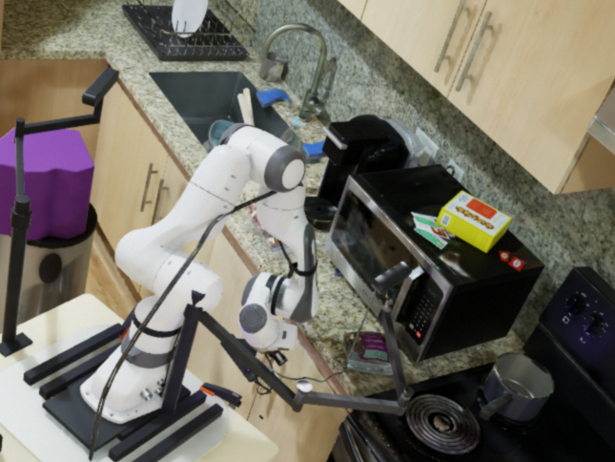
How far back from the lens is the black stove control panel near x=577, y=338 in m?
2.19
From this vantage point, how far off is the spot at x=119, y=453 in m?
1.90
Which sits closer to the camera, the spot at x=564, y=287 or the spot at x=79, y=433, in this frame?
spot at x=79, y=433
